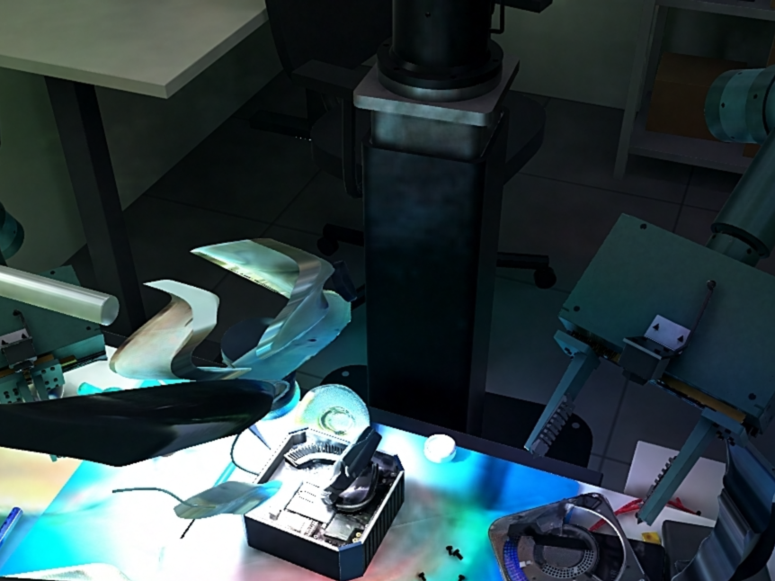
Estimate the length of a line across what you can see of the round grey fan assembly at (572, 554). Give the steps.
Physical span ≈ 11.5 cm
Endpoints: (501, 575), (627, 538)
Apparent span = √((627 − 501)² + (575 − 538)²) = 131 px
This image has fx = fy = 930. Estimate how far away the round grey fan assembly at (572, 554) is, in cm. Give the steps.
Distance from the camera = focal length × physical span ÷ apparent span = 930 × 11.5 ÷ 131 = 81.6 cm
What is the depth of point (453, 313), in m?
1.121
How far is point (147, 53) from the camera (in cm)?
173.3
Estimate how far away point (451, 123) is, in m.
0.972
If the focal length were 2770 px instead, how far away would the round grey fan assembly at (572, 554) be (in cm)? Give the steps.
Distance from the camera = focal length × physical span ÷ apparent span = 2770 × 11.5 ÷ 131 = 243.2 cm
